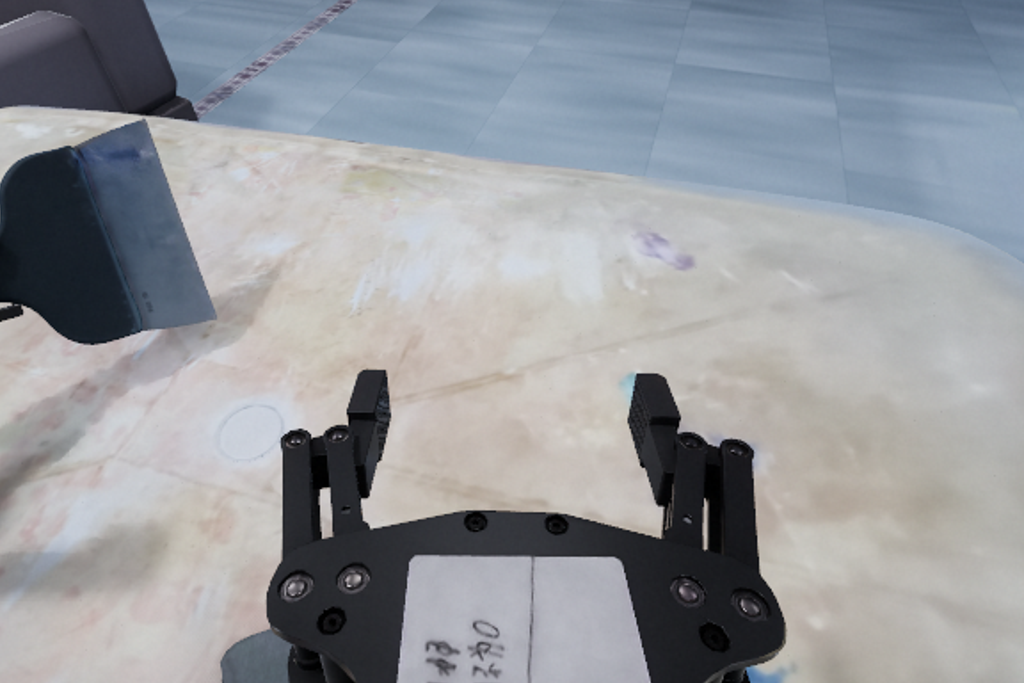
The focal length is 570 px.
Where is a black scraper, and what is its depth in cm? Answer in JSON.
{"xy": [57, 212], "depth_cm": 41.4}
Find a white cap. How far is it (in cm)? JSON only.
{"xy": [251, 434], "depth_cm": 43.8}
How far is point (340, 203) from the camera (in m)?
0.631
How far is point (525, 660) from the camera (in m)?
0.092
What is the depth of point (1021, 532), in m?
0.373
